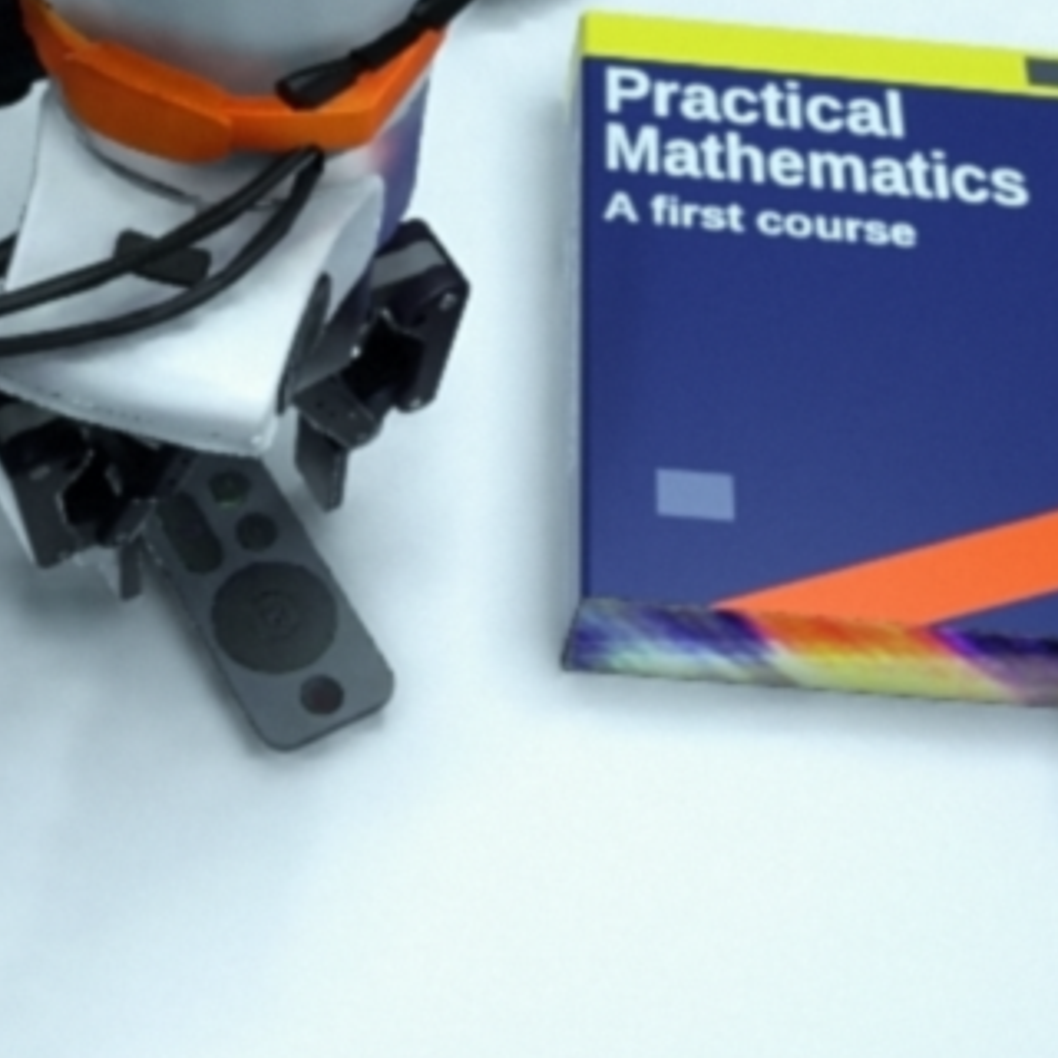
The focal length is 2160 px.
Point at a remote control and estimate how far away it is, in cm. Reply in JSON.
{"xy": [243, 530], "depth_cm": 67.3}
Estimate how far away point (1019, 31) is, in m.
0.830
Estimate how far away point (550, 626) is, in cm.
67.2
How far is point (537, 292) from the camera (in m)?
0.745
